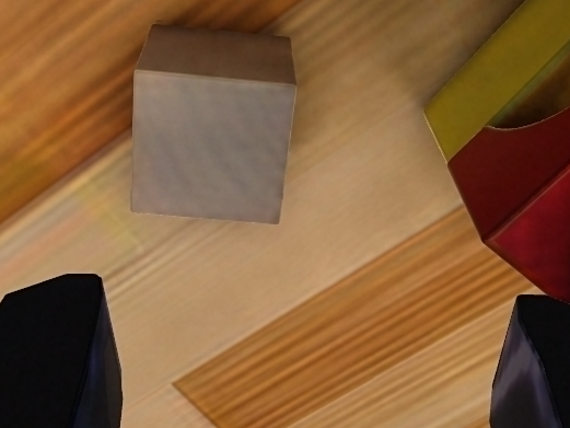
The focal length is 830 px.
Is distance camera to the wooden cube at pixel column 188, row 90 smaller than 85 mm? (yes/no) Answer: no
Find out if the point at column 316, row 199 is farther than 140 mm from the camera
(yes/no) Answer: yes
What's the range from the camera to the point at column 128, row 6? I need it in millimetres. Just the number. Answer: 172
Camera-wise, the point at column 86, row 382 or the red arch at pixel column 508, row 199, which is closer? Answer: point at column 86, row 382
Where along the depth axis is the point at column 197, row 240, counting from the camera? I need it in millimetres. Just the number. Answer: 199
how far is it the red arch at pixel column 508, row 199 to the wooden cube at pixel column 188, row 90
I need it in millimetres. Just the number. Answer: 59
Which is closer: the point at column 13, row 395, the point at column 398, row 55? Answer: point at column 13, row 395
